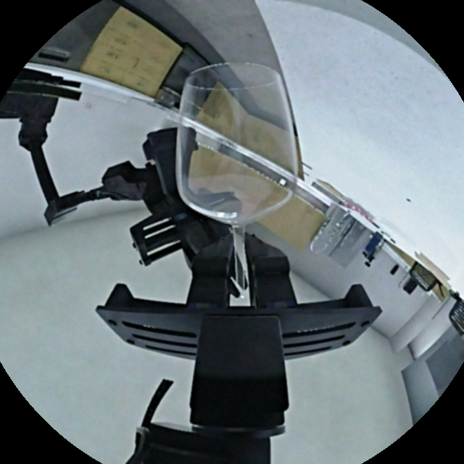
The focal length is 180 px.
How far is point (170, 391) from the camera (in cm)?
105.6
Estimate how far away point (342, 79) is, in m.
0.102
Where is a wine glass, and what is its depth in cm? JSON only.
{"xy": [254, 132], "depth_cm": 7.9}
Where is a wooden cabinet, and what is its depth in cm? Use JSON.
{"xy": [134, 67], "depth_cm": 104.0}
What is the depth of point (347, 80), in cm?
9.8
